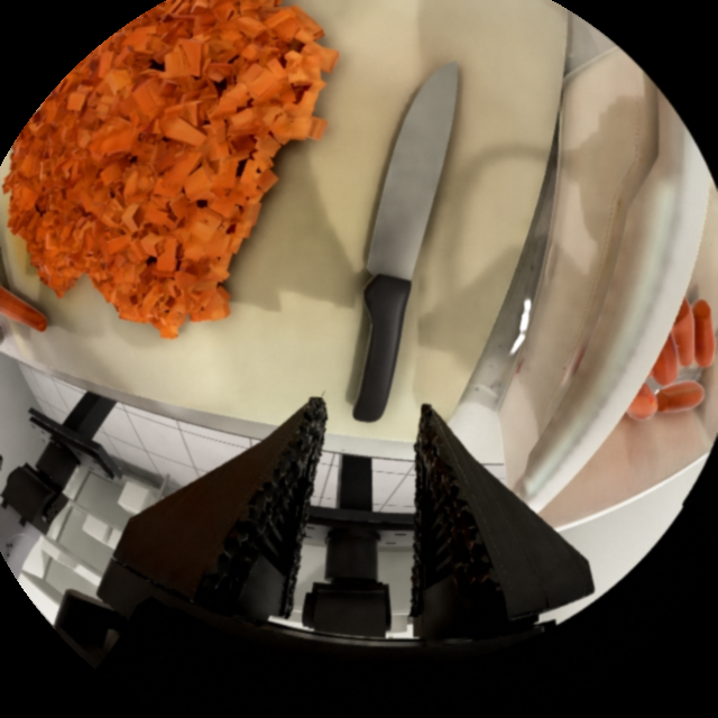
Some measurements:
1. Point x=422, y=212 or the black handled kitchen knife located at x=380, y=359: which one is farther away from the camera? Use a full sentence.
As for point x=422, y=212 and the black handled kitchen knife located at x=380, y=359, the farther away is the black handled kitchen knife located at x=380, y=359.
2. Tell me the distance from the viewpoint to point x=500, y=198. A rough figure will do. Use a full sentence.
Seen from the camera, point x=500, y=198 lies at a depth of 10cm.
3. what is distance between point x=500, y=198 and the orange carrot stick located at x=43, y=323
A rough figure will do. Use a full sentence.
The distance of point x=500, y=198 from the orange carrot stick located at x=43, y=323 is about 33cm.
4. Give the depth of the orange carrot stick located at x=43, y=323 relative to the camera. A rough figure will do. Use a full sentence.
The orange carrot stick located at x=43, y=323 appears at a camera distance of 12cm.
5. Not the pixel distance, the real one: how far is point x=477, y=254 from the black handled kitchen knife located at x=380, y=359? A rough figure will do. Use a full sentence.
A string stretched from point x=477, y=254 to the black handled kitchen knife located at x=380, y=359 would measure 7cm.
